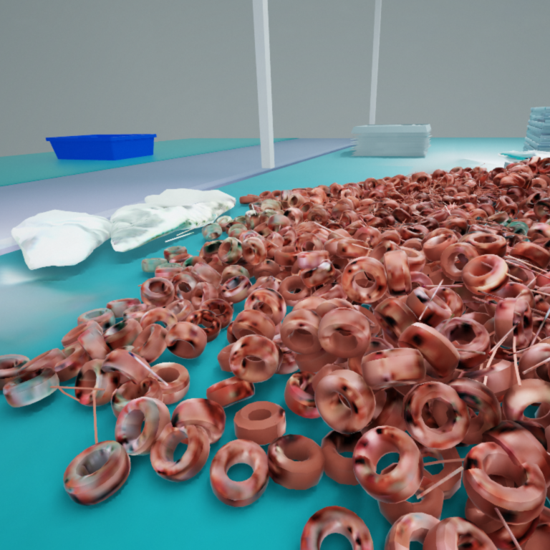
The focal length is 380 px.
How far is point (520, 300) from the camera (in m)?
0.195
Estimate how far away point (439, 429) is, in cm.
15.8
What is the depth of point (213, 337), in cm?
28.2
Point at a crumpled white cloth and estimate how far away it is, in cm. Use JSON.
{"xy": [185, 212], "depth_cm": 52.6}
